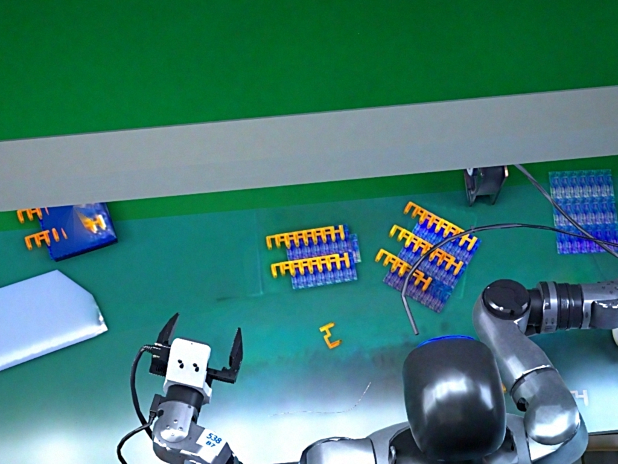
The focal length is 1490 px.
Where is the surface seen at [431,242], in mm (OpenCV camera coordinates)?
(185, 16, 2245)

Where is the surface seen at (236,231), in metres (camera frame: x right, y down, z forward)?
(-0.109, -0.001, 2.243)

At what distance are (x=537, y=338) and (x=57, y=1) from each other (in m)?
0.916

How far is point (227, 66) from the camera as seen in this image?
2.330 metres

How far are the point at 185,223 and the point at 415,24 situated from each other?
0.490 m

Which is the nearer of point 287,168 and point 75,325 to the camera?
point 287,168

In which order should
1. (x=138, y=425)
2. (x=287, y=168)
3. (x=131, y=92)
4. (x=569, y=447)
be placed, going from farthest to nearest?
(x=131, y=92), (x=138, y=425), (x=569, y=447), (x=287, y=168)

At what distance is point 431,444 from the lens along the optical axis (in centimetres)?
163.4

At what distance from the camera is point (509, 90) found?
2.331 metres

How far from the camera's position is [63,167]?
1.373m

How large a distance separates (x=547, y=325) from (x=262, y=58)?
68.1 centimetres

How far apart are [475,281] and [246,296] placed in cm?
34.3

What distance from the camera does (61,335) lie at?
7.134 ft

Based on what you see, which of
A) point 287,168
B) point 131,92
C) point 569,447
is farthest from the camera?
point 131,92

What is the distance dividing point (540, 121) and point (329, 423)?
0.864 meters

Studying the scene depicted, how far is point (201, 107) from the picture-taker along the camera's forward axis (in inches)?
90.79

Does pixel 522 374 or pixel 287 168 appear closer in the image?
pixel 287 168

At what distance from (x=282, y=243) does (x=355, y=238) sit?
0.110 m

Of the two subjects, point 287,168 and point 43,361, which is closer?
point 287,168

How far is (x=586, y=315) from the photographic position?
1934 millimetres

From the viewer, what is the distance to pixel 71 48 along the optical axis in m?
2.331

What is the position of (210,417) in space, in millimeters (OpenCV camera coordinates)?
(-143, 268, 2152)

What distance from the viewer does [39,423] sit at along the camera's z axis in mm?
2142
